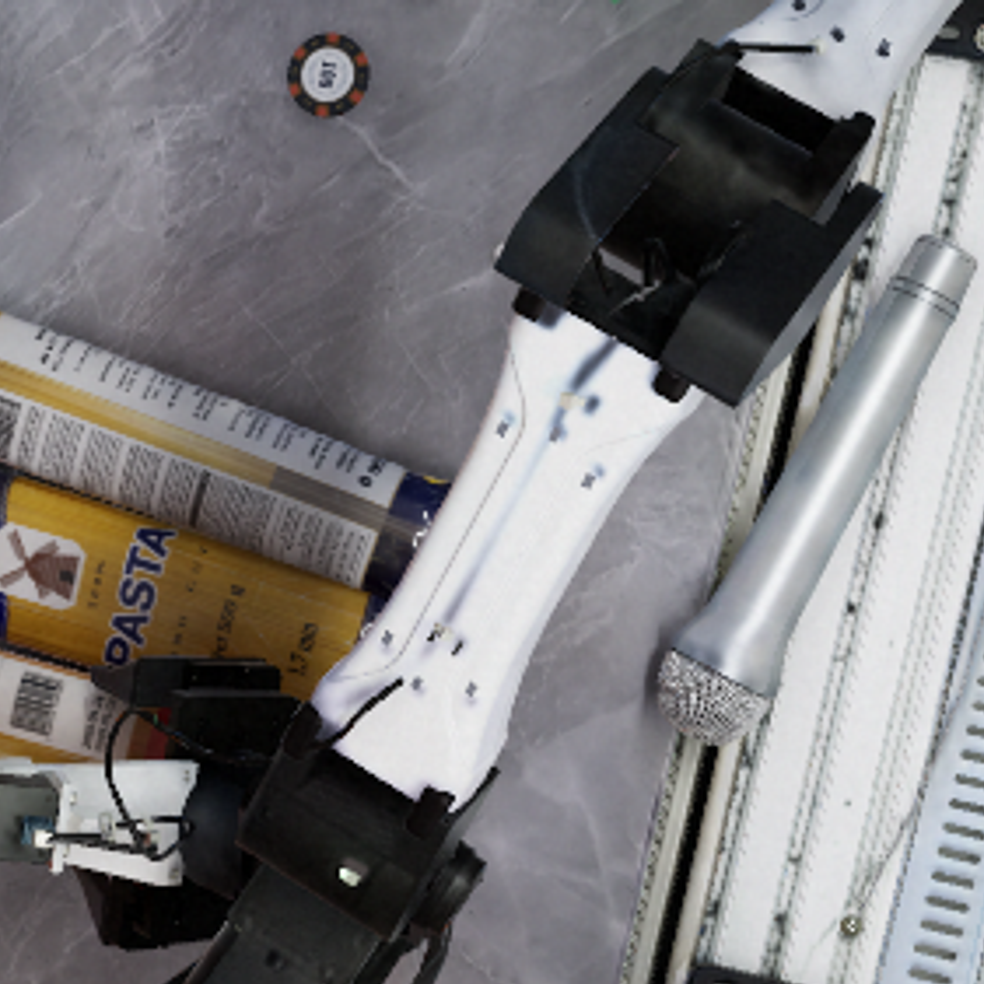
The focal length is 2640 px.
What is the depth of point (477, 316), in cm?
120.1
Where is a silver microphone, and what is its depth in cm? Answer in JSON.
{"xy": [740, 667], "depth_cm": 113.0}
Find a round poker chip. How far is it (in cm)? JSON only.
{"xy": [323, 68], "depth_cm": 121.3}
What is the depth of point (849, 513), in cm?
113.6
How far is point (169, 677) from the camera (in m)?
1.087
